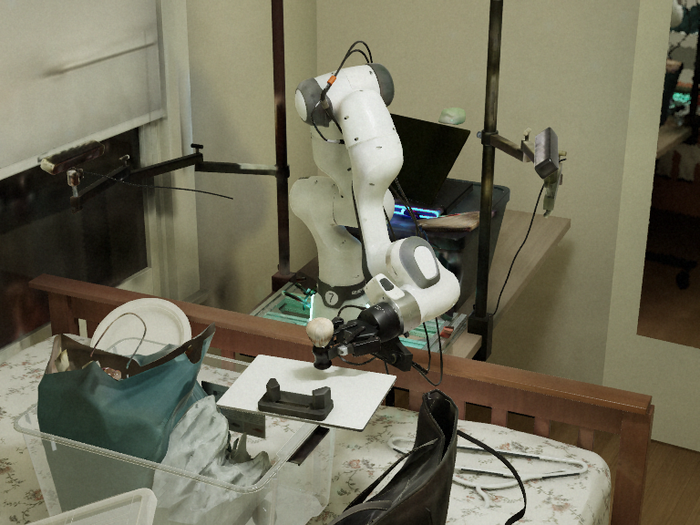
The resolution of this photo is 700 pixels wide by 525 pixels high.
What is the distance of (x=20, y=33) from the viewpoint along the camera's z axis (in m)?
2.994

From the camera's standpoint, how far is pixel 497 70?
2782mm

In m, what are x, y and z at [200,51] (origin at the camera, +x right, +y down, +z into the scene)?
(-0.455, -0.644, 3.669)

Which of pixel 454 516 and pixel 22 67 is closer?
pixel 454 516

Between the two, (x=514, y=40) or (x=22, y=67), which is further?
(x=514, y=40)

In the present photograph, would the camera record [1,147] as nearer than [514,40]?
Yes

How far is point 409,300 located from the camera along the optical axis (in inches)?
96.22

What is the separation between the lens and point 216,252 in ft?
13.003

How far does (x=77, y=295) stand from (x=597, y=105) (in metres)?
1.774

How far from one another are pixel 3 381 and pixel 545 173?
4.618 feet

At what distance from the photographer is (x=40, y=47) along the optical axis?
10.058 feet

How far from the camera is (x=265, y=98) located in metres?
4.046

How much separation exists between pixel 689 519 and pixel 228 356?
1.638 metres

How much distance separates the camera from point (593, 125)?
387.3 cm

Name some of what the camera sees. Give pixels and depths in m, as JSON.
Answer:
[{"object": "clothing hanger", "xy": [567, 472], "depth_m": 2.516}, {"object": "shaving brush", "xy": [317, 332], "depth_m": 2.309}, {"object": "flat white board", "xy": [342, 386], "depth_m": 2.347}, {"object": "black handbag", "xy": [421, 481], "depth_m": 2.109}]

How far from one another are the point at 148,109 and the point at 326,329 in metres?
1.430

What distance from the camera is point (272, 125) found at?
412.0 centimetres

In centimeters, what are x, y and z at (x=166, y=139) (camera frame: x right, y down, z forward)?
(-54.9, -36.6, 359.3)
